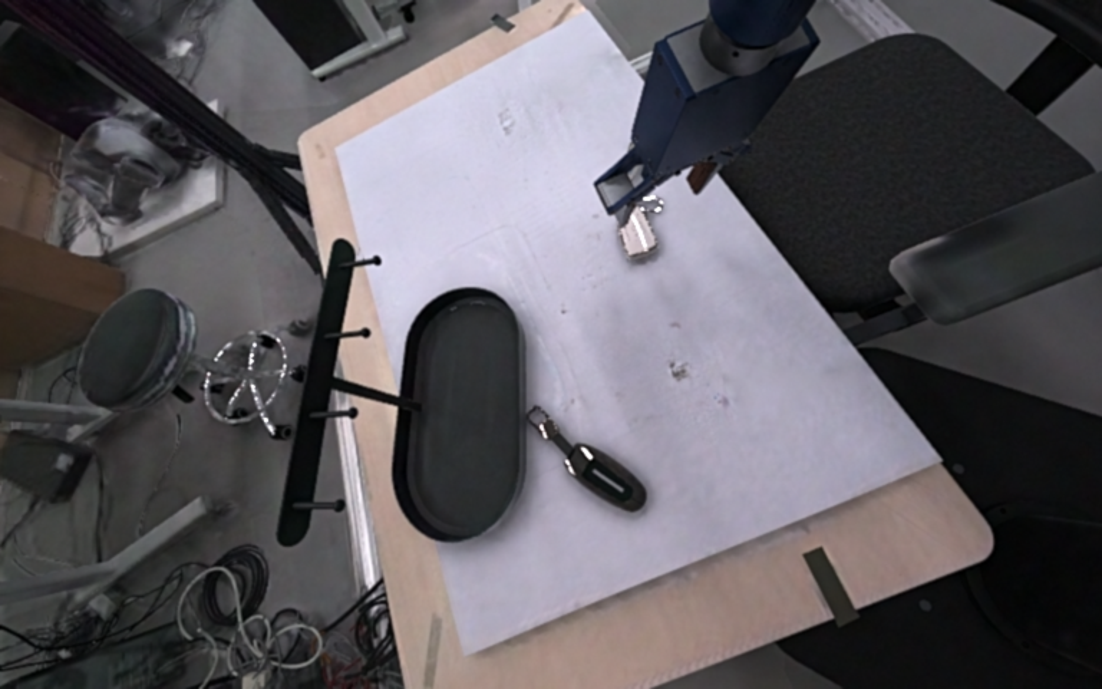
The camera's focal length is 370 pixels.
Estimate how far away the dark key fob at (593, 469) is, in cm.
38.6
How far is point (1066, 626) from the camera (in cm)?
39.1
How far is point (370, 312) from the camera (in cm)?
56.1
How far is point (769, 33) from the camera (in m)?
0.173
